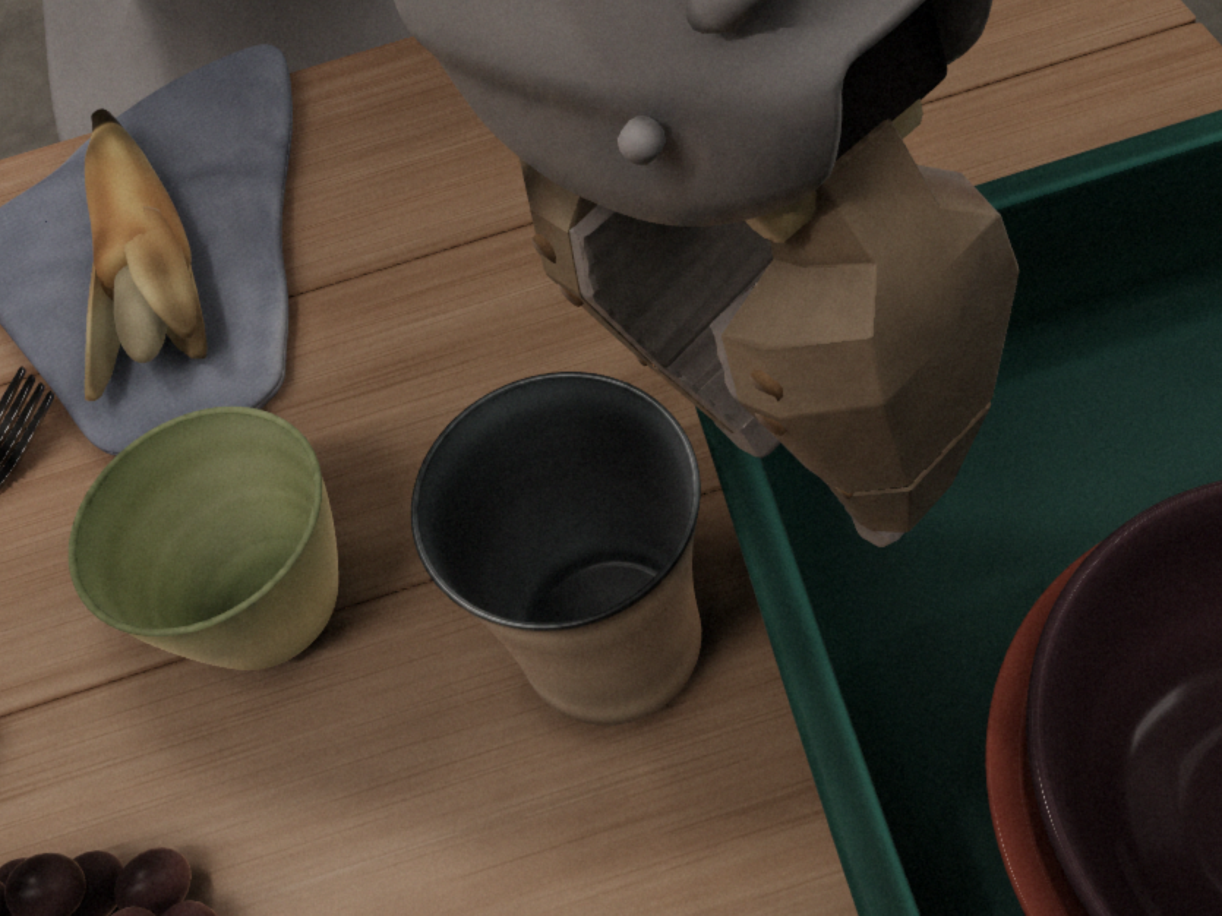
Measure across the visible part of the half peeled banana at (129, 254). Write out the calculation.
Actual span ~ 3.7 cm
Endpoints: (94, 254), (191, 254)
Apparent span = 191 - 94 = 97 px
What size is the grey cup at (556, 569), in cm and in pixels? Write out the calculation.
Actual span ~ 10.6 cm
Endpoints: (556, 371), (556, 710)
Apparent span = 710 - 371 = 339 px
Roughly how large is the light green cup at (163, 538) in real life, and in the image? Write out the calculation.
Actual span ~ 8.3 cm
Endpoints: (69, 538), (336, 538)
Apparent span = 336 - 69 = 267 px
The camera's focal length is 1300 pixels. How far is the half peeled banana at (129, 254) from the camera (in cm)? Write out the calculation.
Distance = focal length * actual span / apparent span = 1300 * 3.7 / 97 = 49.6 cm
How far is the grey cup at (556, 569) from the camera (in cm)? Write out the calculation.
Distance = focal length * actual span / apparent span = 1300 * 10.6 / 339 = 40.6 cm
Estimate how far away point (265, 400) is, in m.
0.509
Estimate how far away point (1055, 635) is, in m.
0.323
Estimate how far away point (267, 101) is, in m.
0.608
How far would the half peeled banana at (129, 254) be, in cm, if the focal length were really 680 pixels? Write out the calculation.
Distance = focal length * actual span / apparent span = 680 * 3.7 / 97 = 25.9 cm
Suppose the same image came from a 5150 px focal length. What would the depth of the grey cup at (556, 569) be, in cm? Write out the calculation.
Distance = focal length * actual span / apparent span = 5150 * 10.6 / 339 = 161.0 cm
